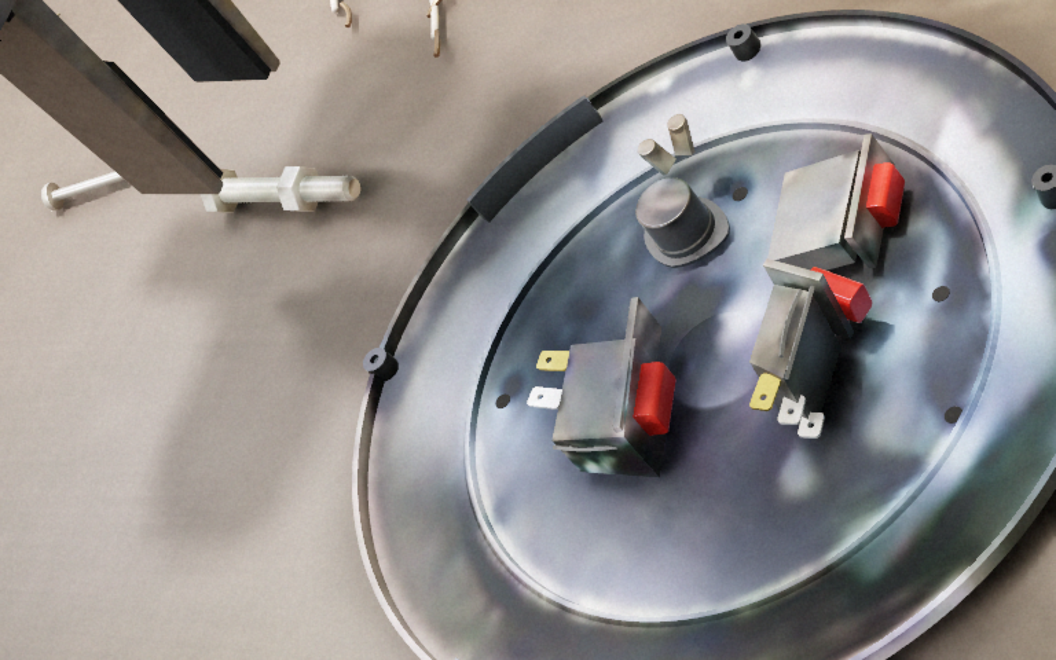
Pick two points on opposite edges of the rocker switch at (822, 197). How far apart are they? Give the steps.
Real size ~ 3.0 cm
Edges: (781, 189), (899, 213)
Size in the image = sqrt((899 - 781)**2 + (213 - 189)**2) = 120 px
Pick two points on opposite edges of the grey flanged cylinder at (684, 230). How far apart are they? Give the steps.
Real size ~ 2.3 cm
Edges: (644, 190), (709, 254)
Size in the image = sqrt((709 - 644)**2 + (254 - 190)**2) = 91 px
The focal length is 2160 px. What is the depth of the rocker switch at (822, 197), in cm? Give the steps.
Depth = focal length * real size / size in the image = 2160 * 3.0 / 120 = 54.0 cm
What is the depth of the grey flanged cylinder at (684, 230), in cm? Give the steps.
Depth = focal length * real size / size in the image = 2160 * 2.3 / 91 = 54.6 cm
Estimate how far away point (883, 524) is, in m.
0.468
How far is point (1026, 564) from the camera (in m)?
0.450
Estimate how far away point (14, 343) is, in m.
0.673
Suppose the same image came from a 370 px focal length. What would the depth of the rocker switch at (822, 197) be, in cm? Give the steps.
Depth = focal length * real size / size in the image = 370 * 3.0 / 120 = 9.2 cm
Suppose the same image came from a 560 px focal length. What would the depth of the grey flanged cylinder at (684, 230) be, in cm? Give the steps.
Depth = focal length * real size / size in the image = 560 * 2.3 / 91 = 14.2 cm
